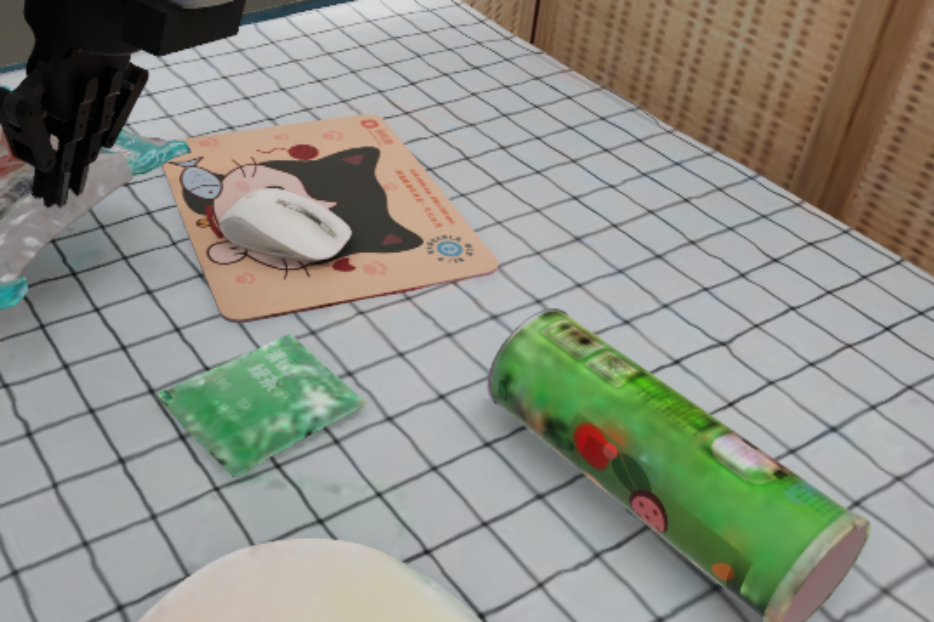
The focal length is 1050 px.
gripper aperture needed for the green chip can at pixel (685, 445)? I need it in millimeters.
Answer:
I'd say 67 mm.
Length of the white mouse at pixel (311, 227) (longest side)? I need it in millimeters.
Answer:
That's around 92 mm.
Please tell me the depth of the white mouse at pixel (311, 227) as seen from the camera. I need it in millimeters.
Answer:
About 754 mm from the camera.
